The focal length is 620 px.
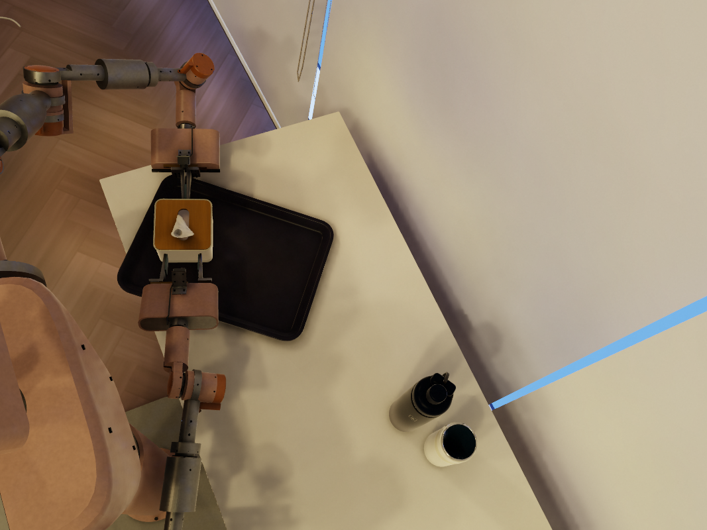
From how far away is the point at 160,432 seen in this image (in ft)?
6.437

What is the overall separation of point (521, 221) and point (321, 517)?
2.286 feet

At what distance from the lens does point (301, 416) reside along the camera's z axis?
1.300m

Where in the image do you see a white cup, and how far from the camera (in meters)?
(441, 445), 1.189 meters

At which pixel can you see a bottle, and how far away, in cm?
(405, 416), 120.8 cm

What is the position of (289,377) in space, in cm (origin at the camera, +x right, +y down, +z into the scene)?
(-13.5, 24.0, 132.6)

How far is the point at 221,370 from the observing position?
1311 mm

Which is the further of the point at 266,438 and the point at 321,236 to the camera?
the point at 321,236

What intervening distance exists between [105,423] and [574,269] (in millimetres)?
786

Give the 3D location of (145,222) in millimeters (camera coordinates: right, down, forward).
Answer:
(-458, -93, 1387)

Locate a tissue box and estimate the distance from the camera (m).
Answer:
(180, 237), 1.279 m

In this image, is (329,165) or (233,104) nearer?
(329,165)

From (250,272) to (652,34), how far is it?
92.5 centimetres

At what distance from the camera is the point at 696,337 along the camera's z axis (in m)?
0.878

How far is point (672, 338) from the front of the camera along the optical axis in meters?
0.921

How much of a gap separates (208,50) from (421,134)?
1508 millimetres

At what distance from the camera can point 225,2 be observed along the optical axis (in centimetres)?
240.3

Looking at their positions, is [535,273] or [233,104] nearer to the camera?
[535,273]

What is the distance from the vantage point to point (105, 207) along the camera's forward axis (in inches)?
88.50

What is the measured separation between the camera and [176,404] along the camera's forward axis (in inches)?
78.78
